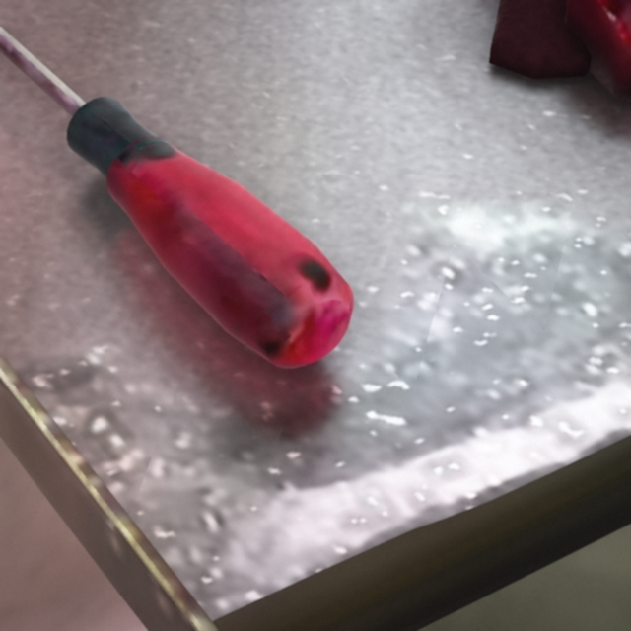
[request] Work out how far the long red screwdriver at (275, 285) is from the camera's viewpoint. Use cm.
[reply] 53.5 cm
[request] How far does the long red screwdriver at (275, 285) sit from the point at (615, 19) in cm?
[reply] 14.8 cm
[request] Camera-to-point at (622, 40) range in cm?
[reply] 62.5 cm
[request] Depth reading at the point at (607, 78) in cm?
[reply] 63.8 cm
[request] quick q: the point at (615, 19) under 30 cm from the cam? Reply YES or NO.
[reply] NO
[request] What distance separates the point at (109, 124) from the point at (622, 40) in cm?
[reply] 14.2 cm
[request] Tell me the distance between the camera and the point at (109, 124). Use cm.
[reply] 58.7 cm
[request] What's the camera depth reading for the point at (129, 186) in cm?
[reply] 57.3 cm
